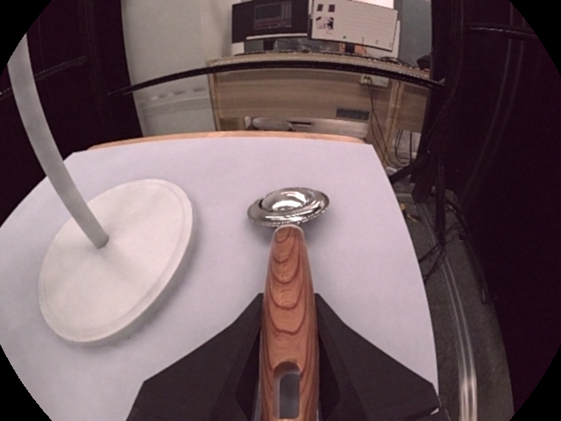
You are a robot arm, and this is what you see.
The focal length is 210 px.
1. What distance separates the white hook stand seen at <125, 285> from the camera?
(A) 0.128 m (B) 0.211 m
A
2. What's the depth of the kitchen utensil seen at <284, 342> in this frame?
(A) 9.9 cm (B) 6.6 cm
B
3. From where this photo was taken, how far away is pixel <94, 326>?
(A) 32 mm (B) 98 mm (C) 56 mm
B
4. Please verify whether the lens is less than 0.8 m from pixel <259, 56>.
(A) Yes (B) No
B
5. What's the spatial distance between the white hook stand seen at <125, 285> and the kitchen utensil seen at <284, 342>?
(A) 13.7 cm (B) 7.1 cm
A
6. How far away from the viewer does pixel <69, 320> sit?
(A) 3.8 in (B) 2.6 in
A
